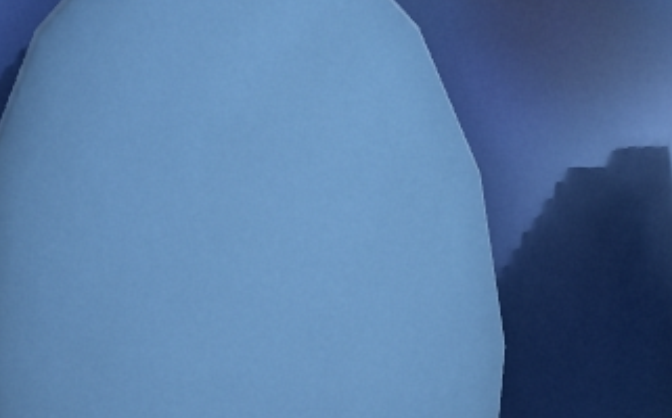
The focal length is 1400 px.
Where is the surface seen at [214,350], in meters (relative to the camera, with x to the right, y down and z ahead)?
(-0.006, 0.007, 0.073)

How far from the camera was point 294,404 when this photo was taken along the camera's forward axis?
0.074 m

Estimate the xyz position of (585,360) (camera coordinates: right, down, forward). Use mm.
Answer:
(17, 10, 95)

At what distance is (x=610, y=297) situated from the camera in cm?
9.6

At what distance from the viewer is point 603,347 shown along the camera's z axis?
0.312 feet

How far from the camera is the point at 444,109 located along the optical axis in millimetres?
81

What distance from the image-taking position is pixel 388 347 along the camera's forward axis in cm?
7.6

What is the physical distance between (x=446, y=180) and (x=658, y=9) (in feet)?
0.088

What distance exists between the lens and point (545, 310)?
0.095 meters

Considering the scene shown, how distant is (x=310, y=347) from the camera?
0.074 meters

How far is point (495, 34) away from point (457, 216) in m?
0.021

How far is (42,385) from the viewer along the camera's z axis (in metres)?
0.074

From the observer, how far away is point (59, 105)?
76mm

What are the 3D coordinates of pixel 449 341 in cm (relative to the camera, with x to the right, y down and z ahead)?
(0.6, 0.7, 7.8)
